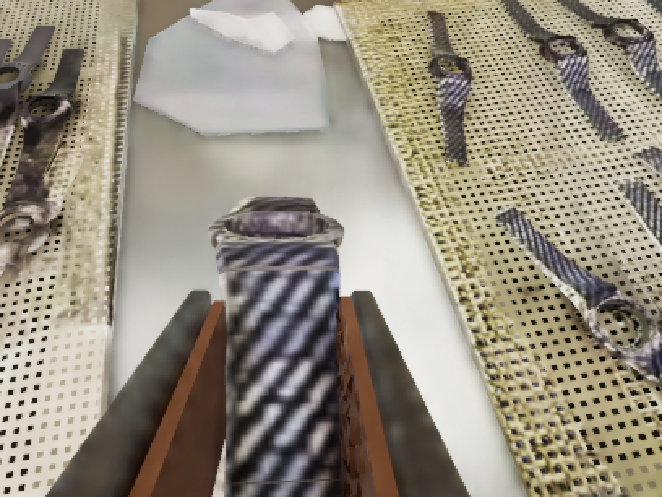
Which of the two, the white tissue at (276, 33) or the dark watch strap at (39, 137), is further from the camera?
(A) the white tissue
(B) the dark watch strap
(A) the white tissue
I want to know how far the striped watch strap at (656, 350) is from the camera.
(A) 27 cm
(B) 13 cm
(A) 27 cm
Guess how far the translucent plastic sheet at (218, 91) is from the lens.
(A) 40 cm
(B) 80 cm
(C) 20 cm
(D) 10 cm
(A) 40 cm
How far into the scene is pixel (599, 151), counting from the camera?
(A) 65 cm
(B) 37 cm
(B) 37 cm
Distance from the dark watch strap at (39, 137) to the translucent plastic sheet at (218, 91)?
(A) 4 cm
(B) 6 cm
(C) 10 cm
(D) 15 cm
(D) 15 cm
Depth check: which is nearer the camera, pixel (531, 65) or pixel (33, 462)?
(A) pixel (531, 65)
(B) pixel (33, 462)
(B) pixel (33, 462)
